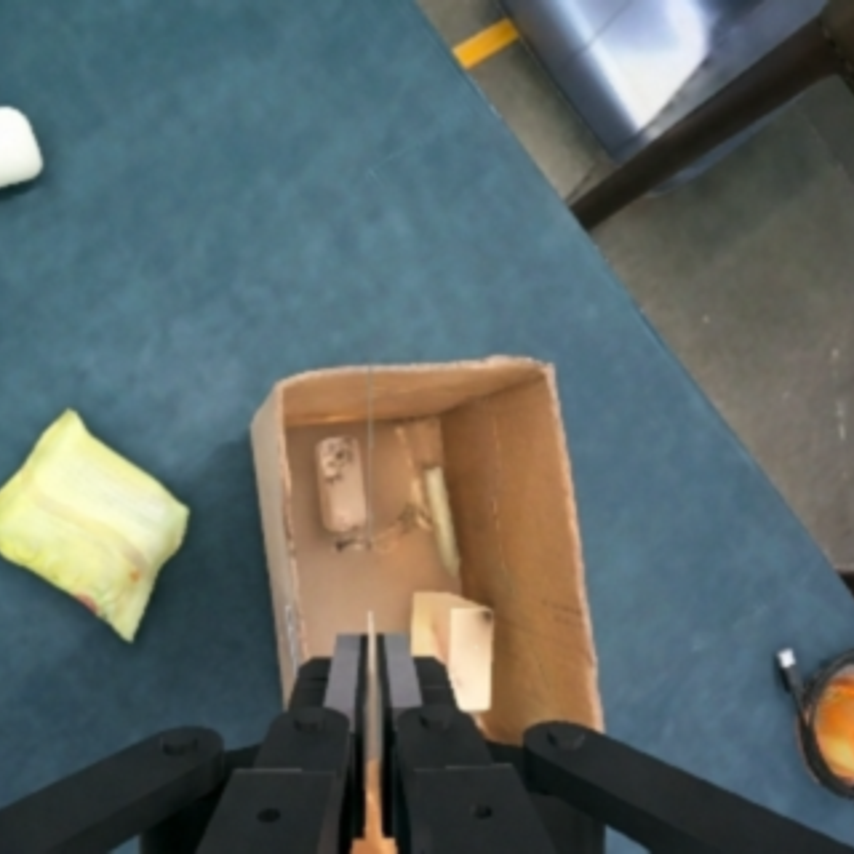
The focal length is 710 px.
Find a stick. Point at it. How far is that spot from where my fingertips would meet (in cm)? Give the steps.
Where the fingertips would meet: pixel (372, 692), depth ≈ 14.4 cm
Stick: pixel (444, 532), depth ≈ 46.6 cm
Ahead = object depth − fingertip depth = 46.6 − 14.4 = 32.2 cm
Right of the fingertips ≈ 4.1 cm
Down from the fingertips ≈ 1.5 cm
Straight-line distance = √(ahead² + right² + down²) = √(32.2² + 4.1² + 1.5²) = 32.5 cm
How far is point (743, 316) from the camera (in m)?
1.484
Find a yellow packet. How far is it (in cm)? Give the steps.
Location: (126, 529)
Edge pixels: (15, 475), (162, 563)
Apparent size = √((162 − 15)² + (563 − 475)²) = 171 px
Physical size ≈ 9.6 cm
Depth = focal length × physical size / apparent size = 710 × 9.6 / 171 = 39.9 cm
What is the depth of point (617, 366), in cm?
53.1
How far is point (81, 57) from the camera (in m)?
0.448
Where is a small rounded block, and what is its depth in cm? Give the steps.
Location: (337, 457)
Edge pixels: (335, 438), (345, 530)
Apparent size = √((345 − 335)² + (530 − 438)²) = 93 px
Physical size ≈ 5.6 cm
Depth = focal length × physical size / apparent size = 710 × 5.6 / 93 = 42.8 cm
